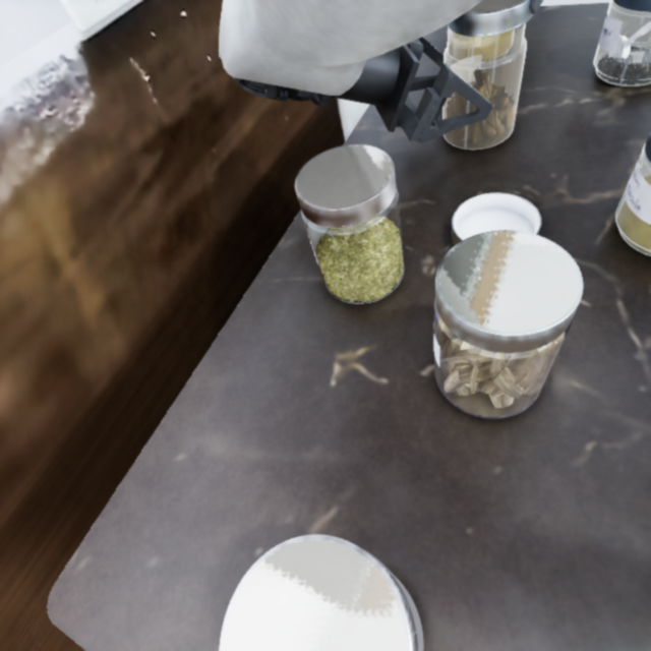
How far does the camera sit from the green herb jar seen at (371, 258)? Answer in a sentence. The green herb jar seen at (371, 258) lies at roughly 34.6 cm from the camera.
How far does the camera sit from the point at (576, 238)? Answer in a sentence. The point at (576, 238) lies at roughly 38.5 cm from the camera.
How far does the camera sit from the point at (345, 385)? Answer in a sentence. The point at (345, 385) lies at roughly 35.2 cm from the camera.
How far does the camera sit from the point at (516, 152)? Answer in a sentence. The point at (516, 152) lies at roughly 46.7 cm from the camera.
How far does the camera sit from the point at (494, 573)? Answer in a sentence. The point at (494, 573) lies at roughly 25.9 cm from the camera.
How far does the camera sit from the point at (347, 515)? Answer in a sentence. The point at (347, 515) lies at roughly 29.5 cm from the camera.
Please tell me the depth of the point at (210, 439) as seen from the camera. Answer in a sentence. By my estimate, the point at (210, 439) is 35.0 cm from the camera.
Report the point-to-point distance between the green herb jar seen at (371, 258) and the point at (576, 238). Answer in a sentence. The distance separating the green herb jar seen at (371, 258) and the point at (576, 238) is roughly 19.5 cm.
